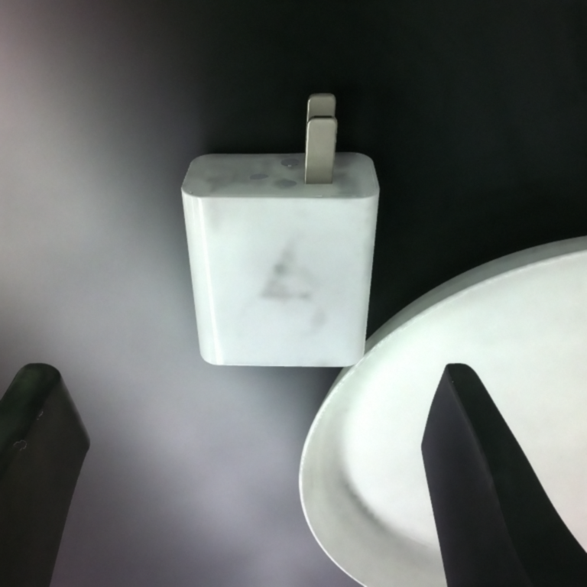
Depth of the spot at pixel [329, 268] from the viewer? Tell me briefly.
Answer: Close to 5.7 in.
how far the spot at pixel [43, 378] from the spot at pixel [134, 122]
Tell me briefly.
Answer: Looks like 3.1 in.
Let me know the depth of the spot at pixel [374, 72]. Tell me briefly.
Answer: Maybe 5.7 in.
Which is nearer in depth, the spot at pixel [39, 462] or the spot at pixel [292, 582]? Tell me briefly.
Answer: Pretty sure it's the spot at pixel [39, 462].
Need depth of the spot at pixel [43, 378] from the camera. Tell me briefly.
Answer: Somewhere near 3.9 in.
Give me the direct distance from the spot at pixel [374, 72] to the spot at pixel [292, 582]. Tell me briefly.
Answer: Close to 8.9 in.
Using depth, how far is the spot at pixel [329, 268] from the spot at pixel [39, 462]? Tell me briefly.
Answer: About 3.0 in apart.
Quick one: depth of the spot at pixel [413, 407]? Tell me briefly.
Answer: The camera is 8.1 in from the spot at pixel [413, 407].
